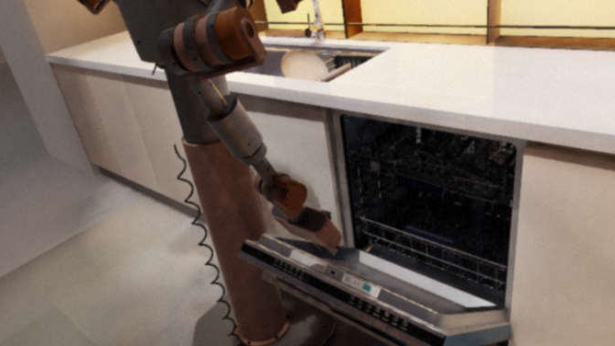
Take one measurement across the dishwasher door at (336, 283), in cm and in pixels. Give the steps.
Physical size: about 67.0 cm
Edge pixels: (242, 245), (490, 345)
Size in pixels = sqrt((490 - 242)^2 + (345 - 245)^2) = 267 px
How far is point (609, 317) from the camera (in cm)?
108.9
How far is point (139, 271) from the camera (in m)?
2.115
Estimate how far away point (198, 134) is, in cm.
125.9
